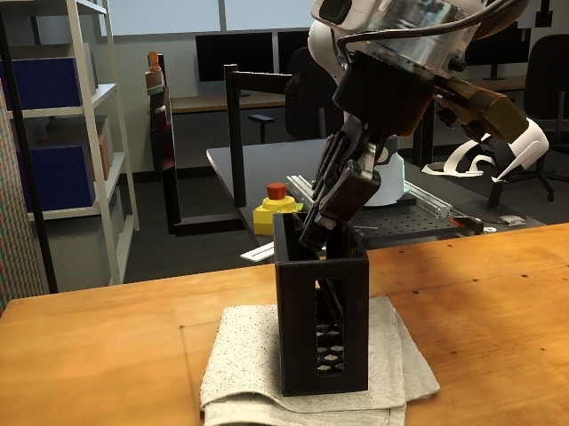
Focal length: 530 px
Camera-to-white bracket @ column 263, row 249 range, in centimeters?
100.2 cm.
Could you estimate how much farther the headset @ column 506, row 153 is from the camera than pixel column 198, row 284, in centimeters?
34.1 cm.
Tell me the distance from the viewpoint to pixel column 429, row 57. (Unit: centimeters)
39.5 cm.
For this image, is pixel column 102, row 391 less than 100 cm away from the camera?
Yes.
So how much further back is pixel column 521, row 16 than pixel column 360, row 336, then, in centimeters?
76.7 cm.
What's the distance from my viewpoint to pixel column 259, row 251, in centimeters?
99.4 cm.
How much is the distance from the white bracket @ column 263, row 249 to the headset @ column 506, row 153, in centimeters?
53.0 cm.
